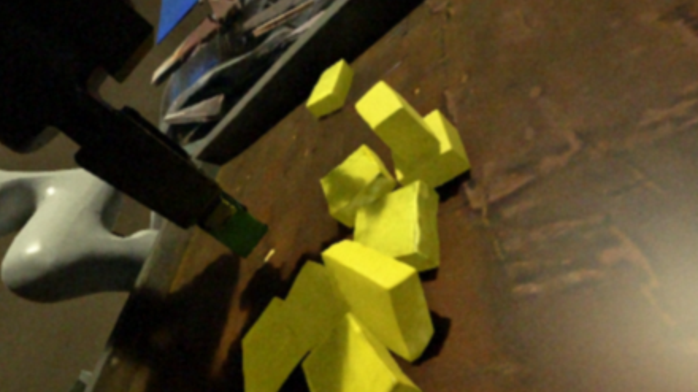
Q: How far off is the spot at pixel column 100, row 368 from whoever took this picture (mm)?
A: about 339 mm
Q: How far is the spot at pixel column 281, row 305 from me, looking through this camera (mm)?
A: about 231 mm
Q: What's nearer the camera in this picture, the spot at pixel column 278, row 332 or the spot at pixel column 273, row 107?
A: the spot at pixel column 278, row 332
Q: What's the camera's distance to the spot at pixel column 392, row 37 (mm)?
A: about 373 mm
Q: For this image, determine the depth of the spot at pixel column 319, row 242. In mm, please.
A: about 266 mm
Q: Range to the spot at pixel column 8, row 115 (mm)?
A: about 142 mm
